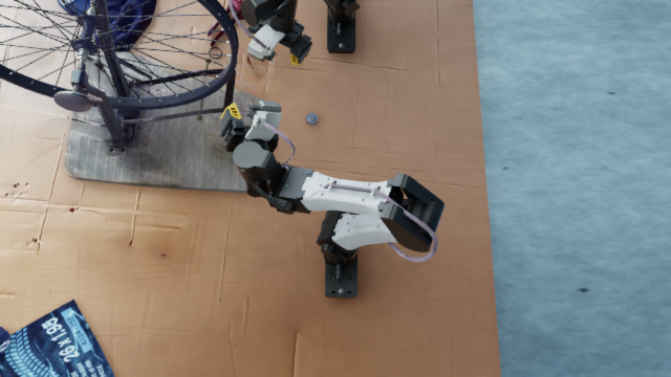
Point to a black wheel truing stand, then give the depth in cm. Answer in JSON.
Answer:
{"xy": [120, 107], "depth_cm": 178.0}

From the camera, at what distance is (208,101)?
1891mm

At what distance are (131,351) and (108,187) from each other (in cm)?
37.9

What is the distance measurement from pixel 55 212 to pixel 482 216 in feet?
3.165

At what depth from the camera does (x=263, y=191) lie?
152.5 centimetres

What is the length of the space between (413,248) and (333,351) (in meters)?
0.374

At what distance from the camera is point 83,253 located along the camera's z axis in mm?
1746

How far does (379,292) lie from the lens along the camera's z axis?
1.750 meters

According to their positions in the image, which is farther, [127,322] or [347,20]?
[347,20]

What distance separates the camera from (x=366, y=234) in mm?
1528

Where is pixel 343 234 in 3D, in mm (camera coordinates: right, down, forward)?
(16, 90, 1579)

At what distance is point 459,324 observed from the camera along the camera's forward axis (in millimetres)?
1733

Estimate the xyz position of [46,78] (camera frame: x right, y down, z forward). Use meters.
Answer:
(-0.690, -0.264, 1.908)

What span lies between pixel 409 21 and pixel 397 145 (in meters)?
0.352

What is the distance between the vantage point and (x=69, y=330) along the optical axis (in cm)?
167.3

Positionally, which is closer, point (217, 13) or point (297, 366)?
point (217, 13)

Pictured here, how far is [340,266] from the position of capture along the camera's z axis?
1.722 metres

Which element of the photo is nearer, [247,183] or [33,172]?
[247,183]
